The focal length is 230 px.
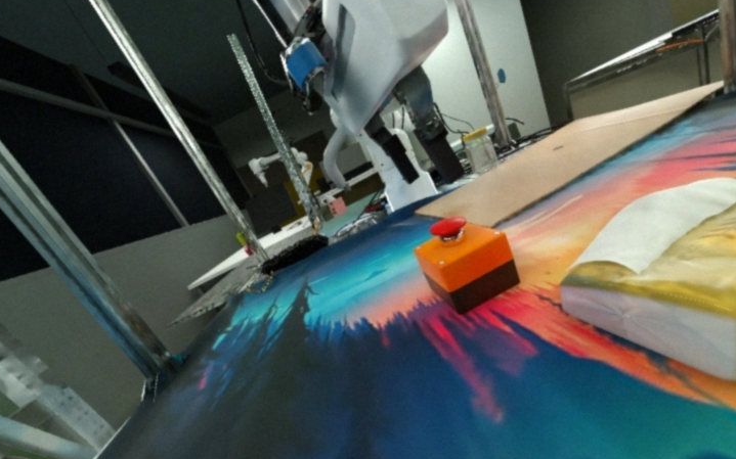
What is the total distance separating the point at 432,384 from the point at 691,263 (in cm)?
17.5

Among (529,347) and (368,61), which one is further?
(529,347)

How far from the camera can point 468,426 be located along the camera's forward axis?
0.152m

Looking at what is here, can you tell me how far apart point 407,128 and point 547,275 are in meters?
1.397

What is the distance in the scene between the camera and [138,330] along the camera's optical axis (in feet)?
1.214

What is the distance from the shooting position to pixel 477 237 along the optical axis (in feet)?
0.806

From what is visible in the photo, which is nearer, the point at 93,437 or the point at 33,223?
the point at 33,223

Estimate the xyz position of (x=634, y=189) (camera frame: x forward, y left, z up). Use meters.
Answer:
(0.314, -0.349, 0.052)

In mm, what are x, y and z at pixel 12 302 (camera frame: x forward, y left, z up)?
(955, 1579, -326)

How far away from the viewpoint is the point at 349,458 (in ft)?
0.536

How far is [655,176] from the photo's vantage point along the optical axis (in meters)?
0.320

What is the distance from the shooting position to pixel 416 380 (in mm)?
197

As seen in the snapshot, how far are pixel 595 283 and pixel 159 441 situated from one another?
47.0 centimetres

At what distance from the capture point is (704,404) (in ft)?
0.395

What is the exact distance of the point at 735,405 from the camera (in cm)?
11.6

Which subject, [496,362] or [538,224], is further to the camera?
[538,224]

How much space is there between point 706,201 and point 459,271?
0.548 ft
